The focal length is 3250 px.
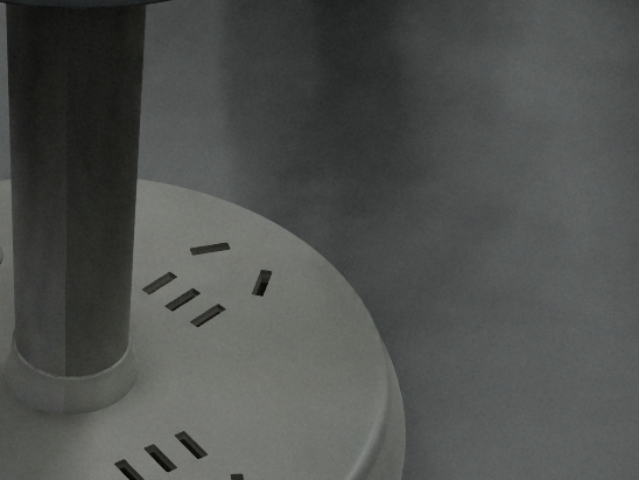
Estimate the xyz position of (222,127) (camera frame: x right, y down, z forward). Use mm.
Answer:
(-21, -24, 685)

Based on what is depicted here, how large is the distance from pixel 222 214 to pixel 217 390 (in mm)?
50

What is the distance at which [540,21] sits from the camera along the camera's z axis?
71.9 cm

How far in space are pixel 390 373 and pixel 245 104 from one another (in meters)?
0.120

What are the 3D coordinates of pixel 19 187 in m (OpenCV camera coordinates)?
(-0.051, -0.009, 0.546)

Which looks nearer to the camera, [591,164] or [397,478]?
[397,478]

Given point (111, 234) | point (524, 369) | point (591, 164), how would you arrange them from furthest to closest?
point (591, 164), point (524, 369), point (111, 234)

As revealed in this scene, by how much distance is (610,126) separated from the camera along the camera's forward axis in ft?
2.266

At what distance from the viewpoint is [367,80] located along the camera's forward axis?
70.0 centimetres

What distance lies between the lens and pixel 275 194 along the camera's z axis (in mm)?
669

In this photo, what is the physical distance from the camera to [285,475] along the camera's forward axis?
562 mm

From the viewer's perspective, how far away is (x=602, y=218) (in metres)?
0.666

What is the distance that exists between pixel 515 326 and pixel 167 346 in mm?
85

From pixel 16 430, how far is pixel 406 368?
93mm

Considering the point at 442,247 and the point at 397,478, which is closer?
the point at 397,478

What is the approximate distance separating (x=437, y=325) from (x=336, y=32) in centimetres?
9.9

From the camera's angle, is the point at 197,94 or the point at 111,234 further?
the point at 197,94

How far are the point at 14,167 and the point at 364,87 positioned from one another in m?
0.166

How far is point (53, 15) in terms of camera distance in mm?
517

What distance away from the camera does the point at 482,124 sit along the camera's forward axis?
0.690m

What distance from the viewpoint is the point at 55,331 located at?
56.2cm

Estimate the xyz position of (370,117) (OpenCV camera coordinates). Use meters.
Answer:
(0.011, -0.026, 0.690)

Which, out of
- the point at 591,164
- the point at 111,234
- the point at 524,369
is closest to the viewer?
the point at 111,234
